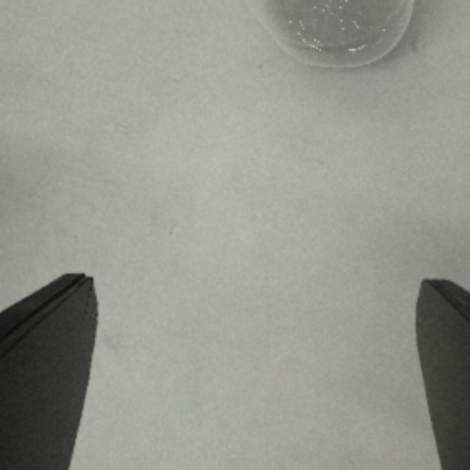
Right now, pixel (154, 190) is 15 cm from the gripper tips.
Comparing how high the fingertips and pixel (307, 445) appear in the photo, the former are higher.
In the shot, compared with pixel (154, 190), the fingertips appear lower.
